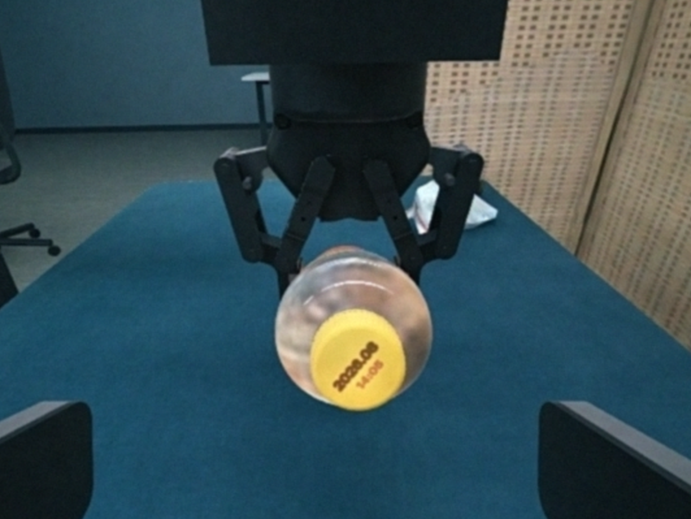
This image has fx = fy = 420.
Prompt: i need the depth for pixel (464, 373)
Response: About 0.368 m

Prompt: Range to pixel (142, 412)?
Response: About 0.329 m

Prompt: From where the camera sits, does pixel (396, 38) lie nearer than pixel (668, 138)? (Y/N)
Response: Y

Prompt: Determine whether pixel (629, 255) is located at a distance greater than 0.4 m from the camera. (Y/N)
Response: Y

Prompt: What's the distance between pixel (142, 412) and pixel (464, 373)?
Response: About 0.271 m

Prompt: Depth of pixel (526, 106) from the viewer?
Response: About 0.916 m

